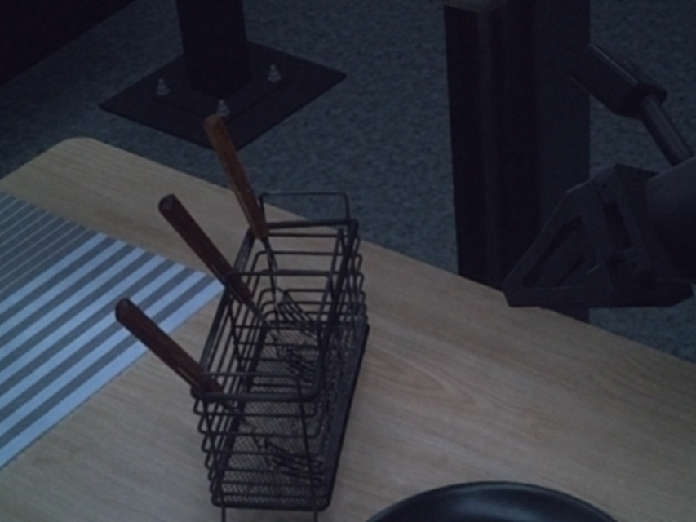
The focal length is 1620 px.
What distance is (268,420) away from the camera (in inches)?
46.93

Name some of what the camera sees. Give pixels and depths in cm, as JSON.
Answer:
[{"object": "fork", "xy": [139, 330], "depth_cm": 98.4}, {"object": "black wire utensil basket", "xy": [356, 327], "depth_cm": 117.0}]

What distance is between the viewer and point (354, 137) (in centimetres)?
266.4

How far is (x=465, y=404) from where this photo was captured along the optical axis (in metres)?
1.19

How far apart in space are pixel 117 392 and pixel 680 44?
1830mm

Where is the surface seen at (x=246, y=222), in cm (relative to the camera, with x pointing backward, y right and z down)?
(-140.9, -8.9, -3.4)

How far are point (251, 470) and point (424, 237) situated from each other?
1.38m

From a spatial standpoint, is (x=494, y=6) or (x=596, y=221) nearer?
(x=596, y=221)

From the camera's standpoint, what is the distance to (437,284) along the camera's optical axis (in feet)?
4.30

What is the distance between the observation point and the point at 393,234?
2426mm

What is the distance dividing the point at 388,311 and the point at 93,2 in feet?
5.07

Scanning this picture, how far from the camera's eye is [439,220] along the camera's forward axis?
2.45 m

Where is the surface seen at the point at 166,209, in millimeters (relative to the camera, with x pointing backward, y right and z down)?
(-1058, -119, -34)

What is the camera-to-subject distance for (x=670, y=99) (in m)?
2.68

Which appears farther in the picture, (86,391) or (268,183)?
(268,183)

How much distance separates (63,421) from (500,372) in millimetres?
329

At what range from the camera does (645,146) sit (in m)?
2.57

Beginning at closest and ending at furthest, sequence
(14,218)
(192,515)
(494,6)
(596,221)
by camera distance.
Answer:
(596,221) → (192,515) → (494,6) → (14,218)
